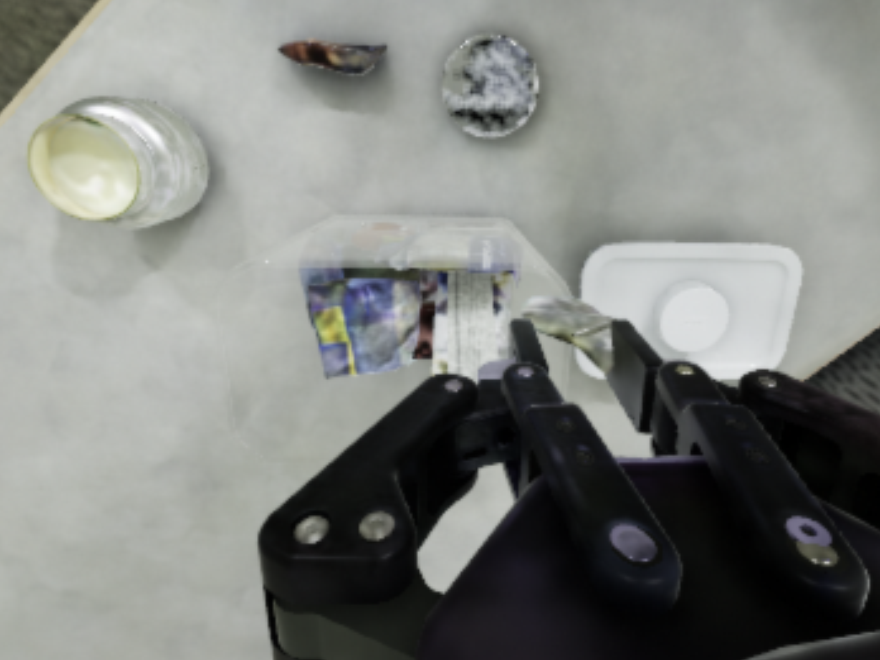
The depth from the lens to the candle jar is 11.0in.
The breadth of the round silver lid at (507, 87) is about 2.5in.
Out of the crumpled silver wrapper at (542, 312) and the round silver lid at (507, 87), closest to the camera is the crumpled silver wrapper.
